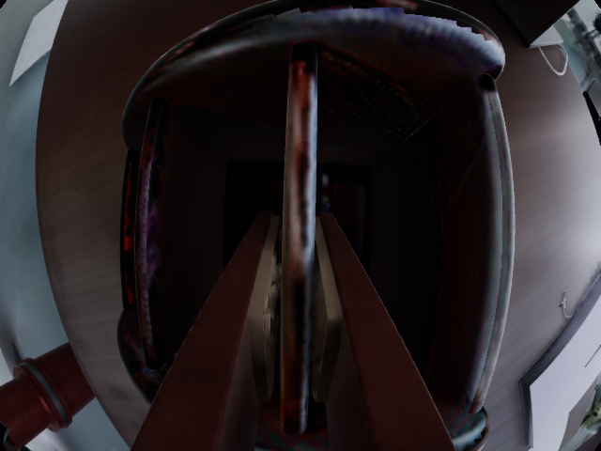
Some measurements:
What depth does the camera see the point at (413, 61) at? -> 0.048 m
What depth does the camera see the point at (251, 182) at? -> 0.149 m
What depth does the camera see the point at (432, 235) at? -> 0.078 m
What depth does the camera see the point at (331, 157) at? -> 0.137 m
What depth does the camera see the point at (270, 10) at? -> 0.037 m
